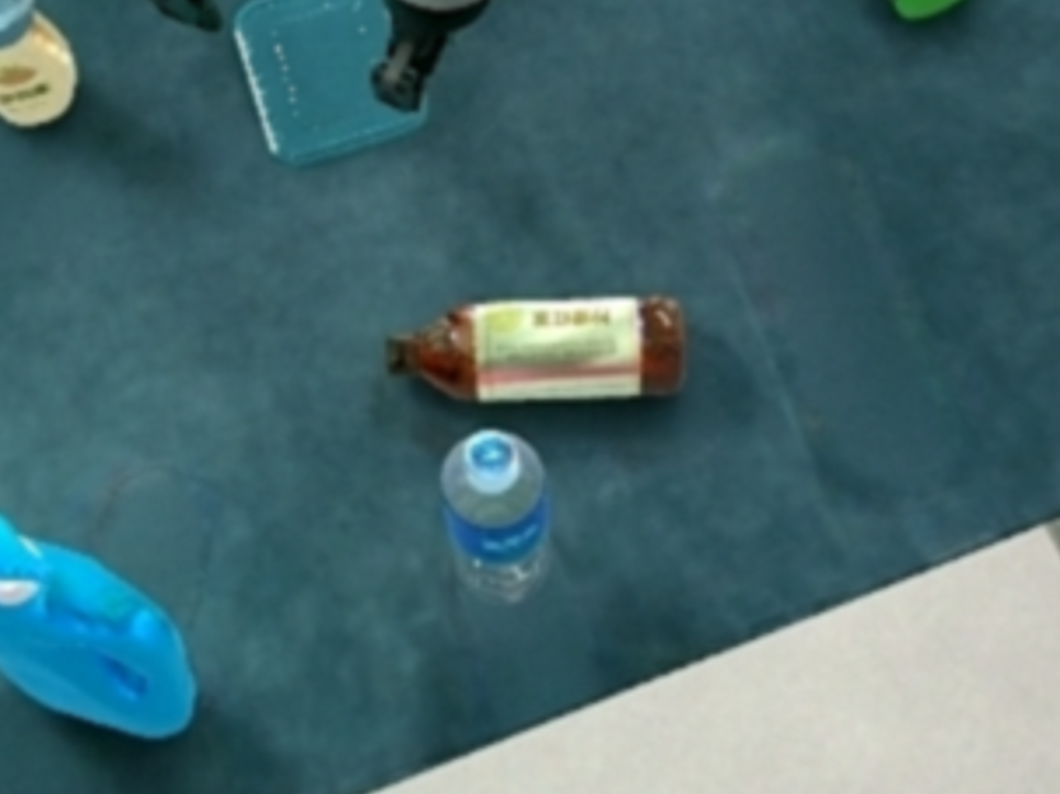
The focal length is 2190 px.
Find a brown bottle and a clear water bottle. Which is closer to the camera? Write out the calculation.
Brown bottle: at (530, 334), depth ≈ 144.0 cm
Clear water bottle: at (488, 543), depth ≈ 129.8 cm
Compare the depths: 129.8 < 144.0
Closer: clear water bottle
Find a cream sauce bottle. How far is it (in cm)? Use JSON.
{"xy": [36, 61], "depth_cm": 155.1}
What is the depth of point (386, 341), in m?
1.47
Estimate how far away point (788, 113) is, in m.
1.55
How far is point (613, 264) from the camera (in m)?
1.52
